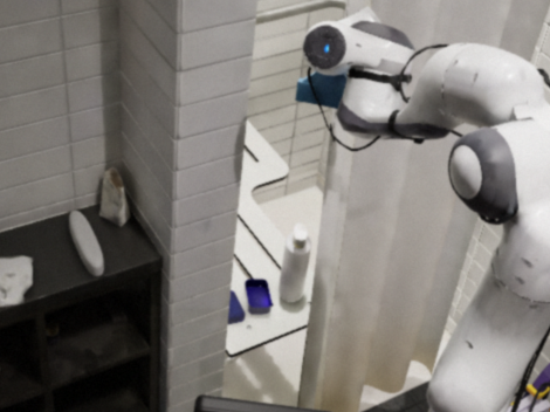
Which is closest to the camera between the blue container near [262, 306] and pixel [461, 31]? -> Pixel [461, 31].
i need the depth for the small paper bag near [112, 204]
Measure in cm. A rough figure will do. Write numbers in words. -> One hundred ninety-nine centimetres.
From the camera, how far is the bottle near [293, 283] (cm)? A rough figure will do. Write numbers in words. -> Two hundred forty-two centimetres.
